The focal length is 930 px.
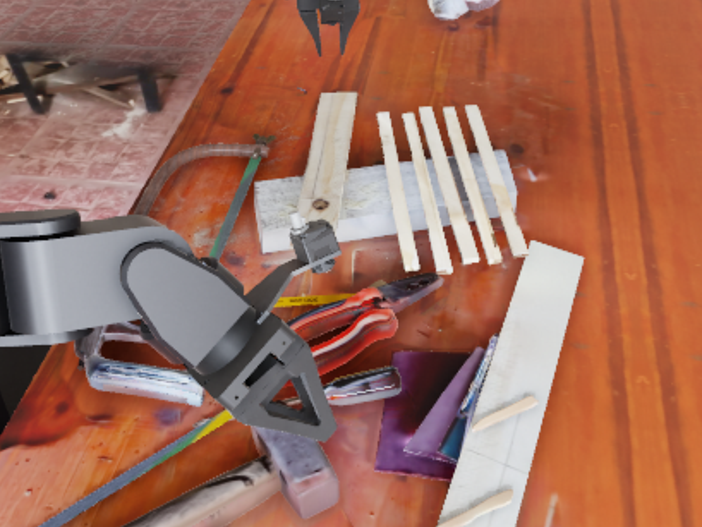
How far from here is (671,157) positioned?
3.738ft

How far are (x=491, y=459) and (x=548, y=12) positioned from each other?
89.5cm

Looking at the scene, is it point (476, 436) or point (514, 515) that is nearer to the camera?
point (514, 515)

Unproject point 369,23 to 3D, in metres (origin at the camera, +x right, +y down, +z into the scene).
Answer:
(0.029, -0.378, 1.449)

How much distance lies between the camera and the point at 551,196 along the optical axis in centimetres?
108.5

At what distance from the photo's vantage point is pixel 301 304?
94.7 cm

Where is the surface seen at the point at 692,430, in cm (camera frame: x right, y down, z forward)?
(29.1, 14.1, 81.9)

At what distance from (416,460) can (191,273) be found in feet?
1.03

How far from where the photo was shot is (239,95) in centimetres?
129.0

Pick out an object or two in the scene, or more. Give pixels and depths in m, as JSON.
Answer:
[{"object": "long plank", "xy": [531, 352], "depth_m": 0.873}, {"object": "wooden board", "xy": [328, 182], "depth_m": 1.045}]

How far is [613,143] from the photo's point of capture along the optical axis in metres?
1.17

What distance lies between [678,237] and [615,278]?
0.341 ft

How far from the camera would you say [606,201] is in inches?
42.28

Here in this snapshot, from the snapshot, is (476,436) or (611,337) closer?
(476,436)

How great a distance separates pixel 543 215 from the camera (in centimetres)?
105.8

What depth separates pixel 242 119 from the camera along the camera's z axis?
1.24m

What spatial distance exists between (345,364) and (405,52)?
0.64 meters

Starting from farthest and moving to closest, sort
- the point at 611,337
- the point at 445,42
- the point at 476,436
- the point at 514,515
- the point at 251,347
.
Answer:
the point at 445,42
the point at 611,337
the point at 476,436
the point at 514,515
the point at 251,347
